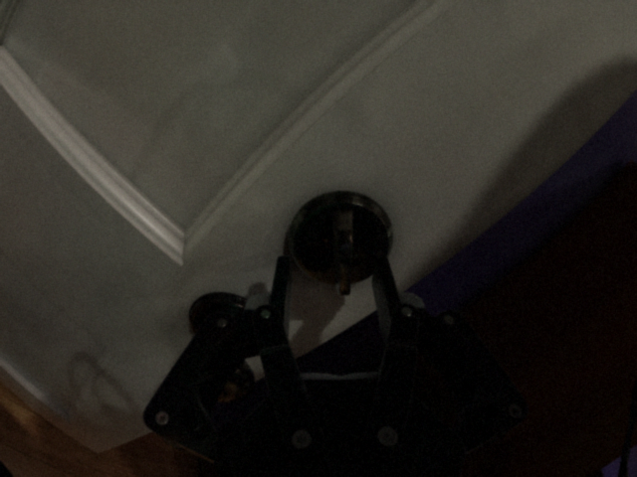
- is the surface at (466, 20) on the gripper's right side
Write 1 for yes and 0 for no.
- 1
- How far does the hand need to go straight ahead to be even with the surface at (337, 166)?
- Approximately 2.3 centimeters.
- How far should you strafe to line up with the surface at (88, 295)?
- That's 22.0 centimeters left.
